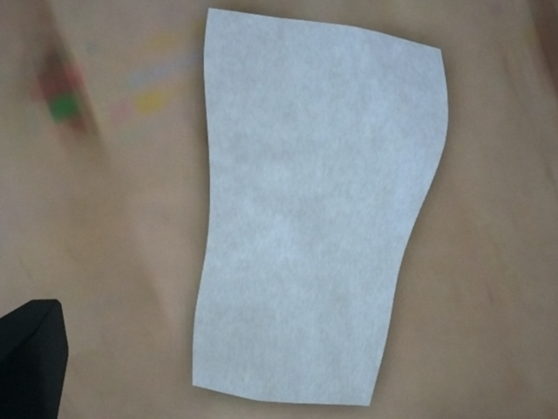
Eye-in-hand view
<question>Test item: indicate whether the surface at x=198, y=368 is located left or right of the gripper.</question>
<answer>Left.</answer>
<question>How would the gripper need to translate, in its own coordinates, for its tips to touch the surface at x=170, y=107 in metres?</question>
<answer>Left by 0.037 m / up by 0.013 m / forward by 0.098 m.</answer>
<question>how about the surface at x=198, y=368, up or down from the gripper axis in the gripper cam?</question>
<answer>Down.</answer>
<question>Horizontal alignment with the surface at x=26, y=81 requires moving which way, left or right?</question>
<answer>Left.</answer>
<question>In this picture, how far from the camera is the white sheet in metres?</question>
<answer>0.197 m.</answer>
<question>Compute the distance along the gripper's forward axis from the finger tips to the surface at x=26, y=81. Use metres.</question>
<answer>0.101 m.</answer>
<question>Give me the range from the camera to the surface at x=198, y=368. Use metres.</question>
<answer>0.193 m.</answer>
